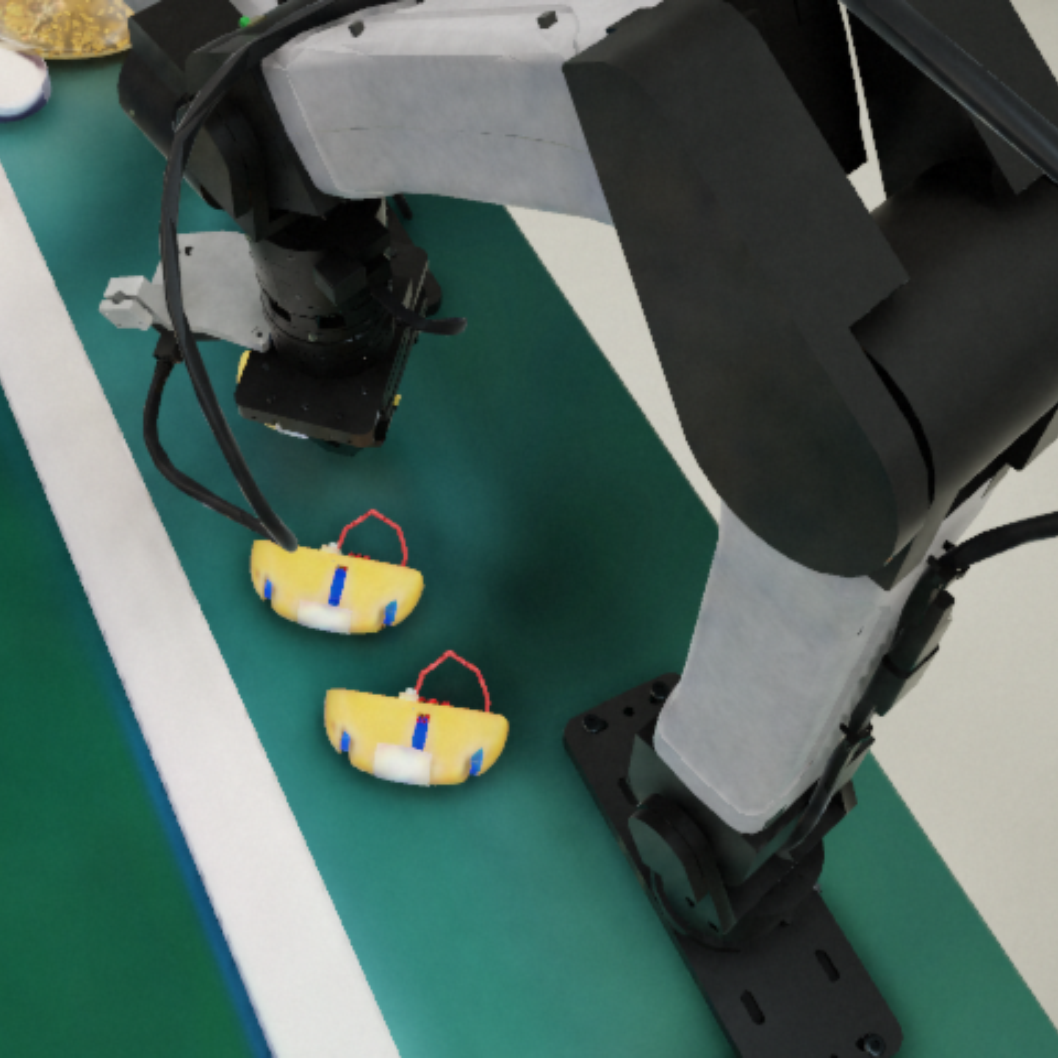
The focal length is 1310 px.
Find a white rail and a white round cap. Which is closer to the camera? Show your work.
White rail: at (126, 591), depth ~ 68.0 cm
White round cap: at (9, 91), depth ~ 82.9 cm
Comparison: 68.0 < 82.9
Closer: white rail
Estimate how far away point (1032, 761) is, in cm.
144.4
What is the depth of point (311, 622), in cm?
66.3
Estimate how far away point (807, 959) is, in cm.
59.4
